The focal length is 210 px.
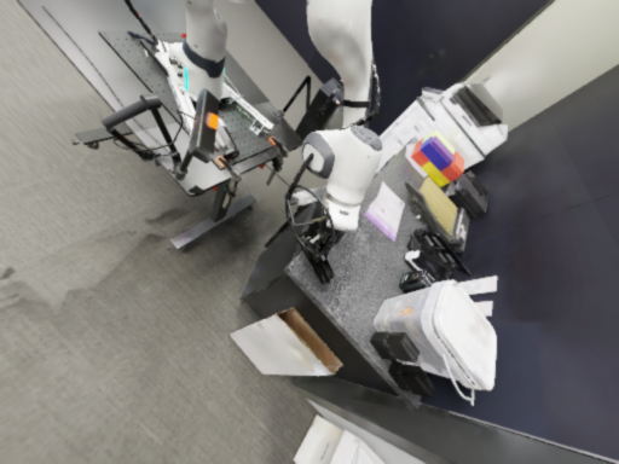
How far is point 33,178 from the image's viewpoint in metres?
1.089

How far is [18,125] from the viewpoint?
114.2 cm

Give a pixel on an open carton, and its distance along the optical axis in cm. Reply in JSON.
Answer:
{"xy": [290, 342], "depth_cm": 83.1}

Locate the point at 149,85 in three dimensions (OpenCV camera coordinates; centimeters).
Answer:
(-55.2, -50.7, 72.6)

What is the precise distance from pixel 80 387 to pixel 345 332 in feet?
3.864

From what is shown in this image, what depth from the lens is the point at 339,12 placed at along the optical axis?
32.8 centimetres

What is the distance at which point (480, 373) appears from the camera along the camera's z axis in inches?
20.41

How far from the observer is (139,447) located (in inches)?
36.28

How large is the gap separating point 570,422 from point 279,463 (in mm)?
1298

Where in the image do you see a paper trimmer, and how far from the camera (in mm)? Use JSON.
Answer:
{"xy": [433, 213], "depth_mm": 1078}

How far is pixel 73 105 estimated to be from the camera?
130.5 cm

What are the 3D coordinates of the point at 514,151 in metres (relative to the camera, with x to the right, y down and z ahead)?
(1.597, -0.626, 1.641)

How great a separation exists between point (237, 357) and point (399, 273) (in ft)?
3.365

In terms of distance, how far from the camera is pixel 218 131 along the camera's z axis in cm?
75.4

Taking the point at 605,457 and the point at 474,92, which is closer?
the point at 605,457

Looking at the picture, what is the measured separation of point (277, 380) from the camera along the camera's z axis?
127.5 centimetres

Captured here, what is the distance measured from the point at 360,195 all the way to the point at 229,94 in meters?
0.736

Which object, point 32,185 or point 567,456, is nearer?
point 567,456

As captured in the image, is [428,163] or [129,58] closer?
[129,58]
